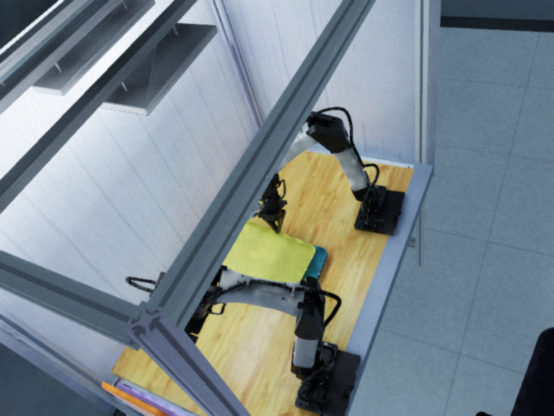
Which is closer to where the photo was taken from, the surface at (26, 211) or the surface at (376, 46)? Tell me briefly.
The surface at (26, 211), I think.
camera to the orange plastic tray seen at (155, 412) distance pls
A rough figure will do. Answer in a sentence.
The depth is 4 ft.
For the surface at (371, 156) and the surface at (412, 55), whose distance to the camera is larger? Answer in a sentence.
That would be the surface at (371, 156).
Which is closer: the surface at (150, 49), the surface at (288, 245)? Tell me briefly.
Should be the surface at (150, 49).
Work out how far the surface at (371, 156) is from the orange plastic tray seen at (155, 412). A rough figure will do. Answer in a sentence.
It comes to 4 ft.
